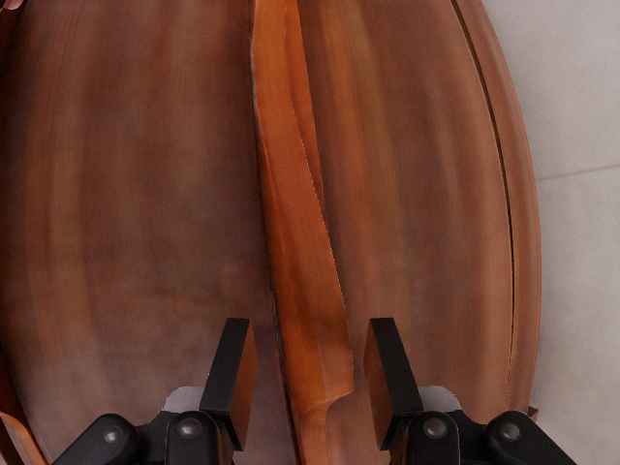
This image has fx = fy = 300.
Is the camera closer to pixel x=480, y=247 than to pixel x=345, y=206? no
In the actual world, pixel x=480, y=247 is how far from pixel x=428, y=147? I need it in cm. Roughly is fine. 7
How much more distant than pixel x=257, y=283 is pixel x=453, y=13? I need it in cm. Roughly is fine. 4
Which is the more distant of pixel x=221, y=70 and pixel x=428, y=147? pixel x=428, y=147
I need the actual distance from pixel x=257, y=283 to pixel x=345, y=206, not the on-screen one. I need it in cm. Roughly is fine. 5
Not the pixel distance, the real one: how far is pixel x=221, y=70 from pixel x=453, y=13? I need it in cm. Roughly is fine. 18
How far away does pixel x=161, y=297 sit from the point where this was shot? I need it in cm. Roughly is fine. 11
